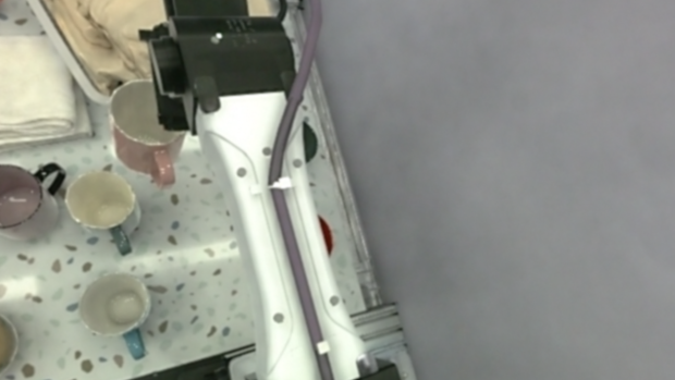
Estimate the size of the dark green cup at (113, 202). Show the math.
Physical size: about 8.7 cm
Edge pixels: (91, 232), (129, 181)
Apparent size = sqrt((129 - 91)^2 + (232 - 181)^2) = 64 px
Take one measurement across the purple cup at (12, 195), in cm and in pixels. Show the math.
Physical size: about 10.2 cm
Edge pixels: (11, 164), (14, 238)
Apparent size = sqrt((14 - 11)^2 + (238 - 164)^2) = 74 px
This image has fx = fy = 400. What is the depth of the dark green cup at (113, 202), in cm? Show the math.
Depth = focal length * physical size / apparent size = 400 * 8.7 / 64 = 54.4 cm
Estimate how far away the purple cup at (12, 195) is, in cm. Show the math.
Depth = focal length * physical size / apparent size = 400 * 10.2 / 74 = 55.1 cm
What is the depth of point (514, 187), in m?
0.468
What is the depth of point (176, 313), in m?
0.632
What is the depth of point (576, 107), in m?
0.385
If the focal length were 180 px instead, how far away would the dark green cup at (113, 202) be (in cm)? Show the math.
Depth = focal length * physical size / apparent size = 180 * 8.7 / 64 = 24.5 cm
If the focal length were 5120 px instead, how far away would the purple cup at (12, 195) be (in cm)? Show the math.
Depth = focal length * physical size / apparent size = 5120 * 10.2 / 74 = 705.7 cm
